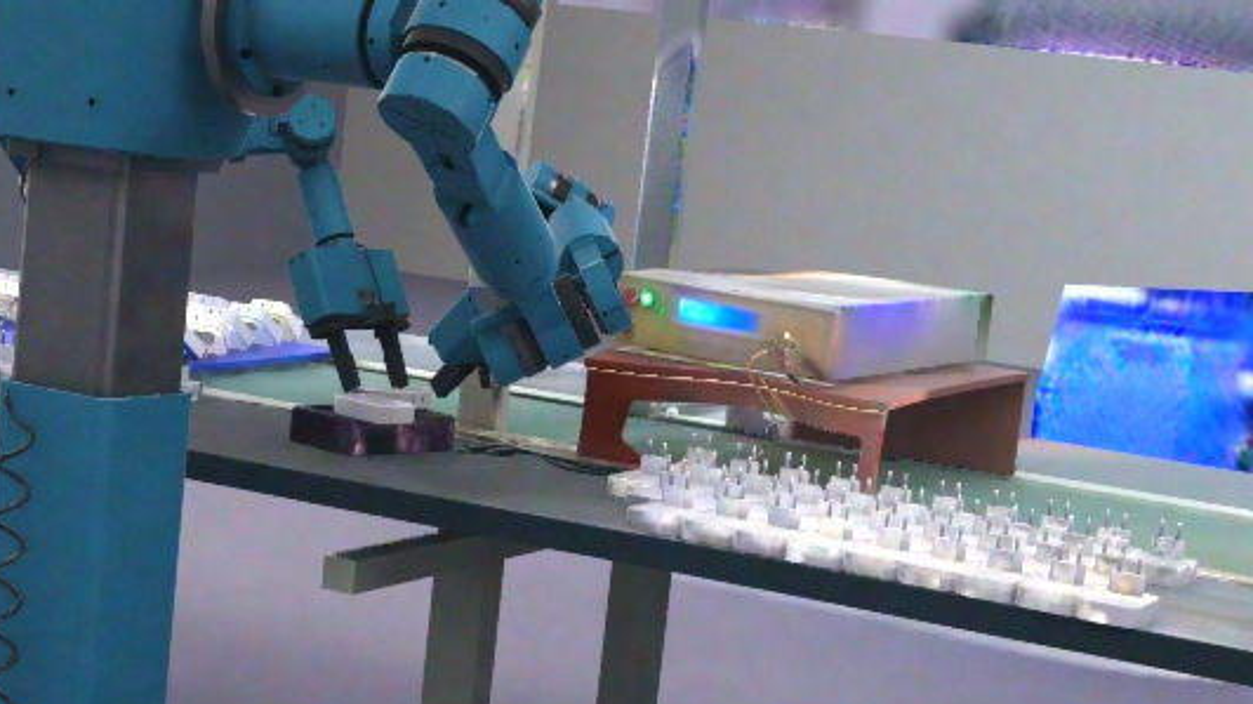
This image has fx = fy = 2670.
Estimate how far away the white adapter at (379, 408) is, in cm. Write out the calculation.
Physical size ≈ 9.2 cm
Endpoints: (334, 408), (413, 408)
Size in pixels = 413 - 334 = 79 px
Distance from the camera = focal length × physical size / size in pixels = 2670 × 9.2 / 79 = 310.9 cm
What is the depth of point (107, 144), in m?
2.46
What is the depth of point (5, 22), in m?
2.51
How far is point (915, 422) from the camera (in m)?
3.42
